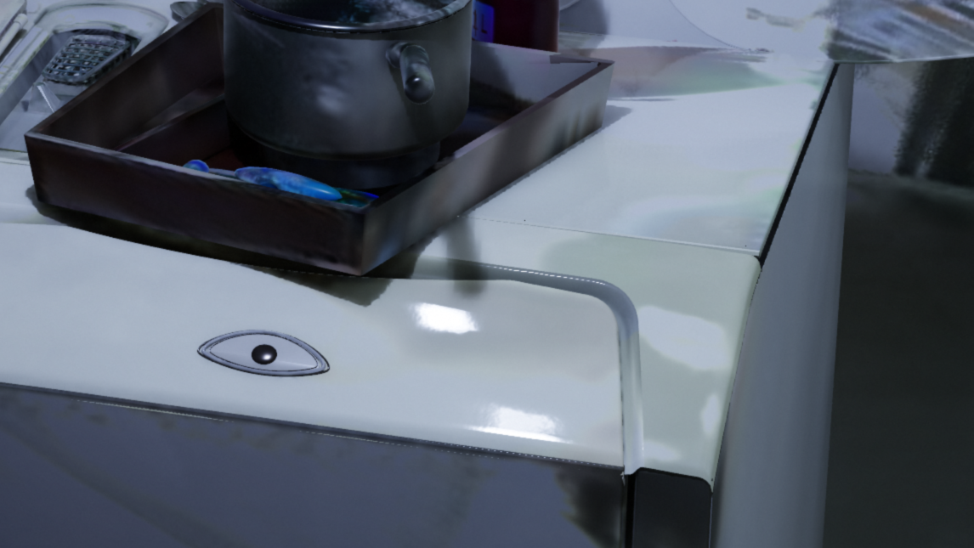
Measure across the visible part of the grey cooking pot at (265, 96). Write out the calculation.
Physical size: about 18.6 cm
Opposite edges: (224, 74), (469, 80)
Size in pixels = sqrt((469 - 224)^2 + (80 - 74)^2) = 245 px
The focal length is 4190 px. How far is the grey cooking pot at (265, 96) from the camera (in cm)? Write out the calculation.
Depth = focal length * physical size / size in pixels = 4190 * 18.6 / 245 = 318.1 cm
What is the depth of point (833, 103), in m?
3.473
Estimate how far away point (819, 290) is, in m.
3.535
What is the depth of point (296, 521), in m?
3.087
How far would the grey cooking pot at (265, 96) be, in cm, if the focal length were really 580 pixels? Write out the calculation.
Depth = focal length * physical size / size in pixels = 580 * 18.6 / 245 = 44.0 cm
